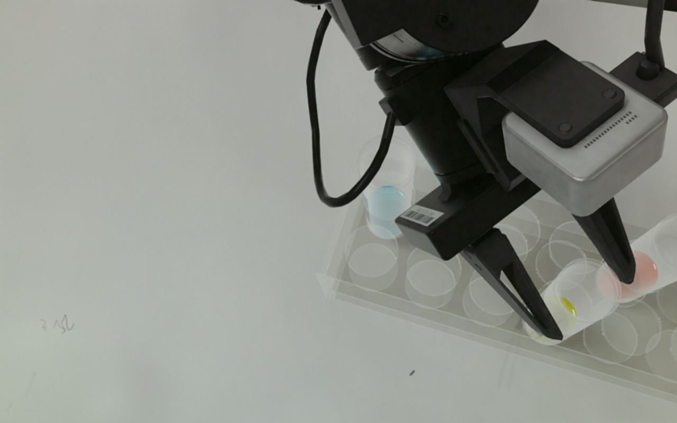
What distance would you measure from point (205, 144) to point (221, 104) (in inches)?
1.30

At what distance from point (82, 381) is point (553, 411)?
303mm

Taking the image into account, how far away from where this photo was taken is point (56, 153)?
524mm

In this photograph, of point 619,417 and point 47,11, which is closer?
point 619,417

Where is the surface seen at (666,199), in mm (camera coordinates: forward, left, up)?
(480, -221, 8)

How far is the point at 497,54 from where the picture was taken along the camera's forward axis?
0.292 m

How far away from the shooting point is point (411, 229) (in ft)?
1.085

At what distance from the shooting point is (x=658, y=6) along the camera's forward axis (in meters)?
0.234

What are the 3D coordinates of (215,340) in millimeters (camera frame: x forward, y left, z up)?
(471, 82, -85)

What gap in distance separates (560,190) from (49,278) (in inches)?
14.73

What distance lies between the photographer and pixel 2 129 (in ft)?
1.748

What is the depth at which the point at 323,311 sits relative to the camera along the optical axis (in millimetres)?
472

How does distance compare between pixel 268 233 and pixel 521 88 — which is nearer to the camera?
pixel 521 88

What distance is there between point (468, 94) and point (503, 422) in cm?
24.5

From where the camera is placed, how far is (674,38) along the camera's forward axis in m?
0.518

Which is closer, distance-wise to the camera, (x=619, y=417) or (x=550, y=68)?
(x=550, y=68)

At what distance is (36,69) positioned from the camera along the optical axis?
0.548 metres
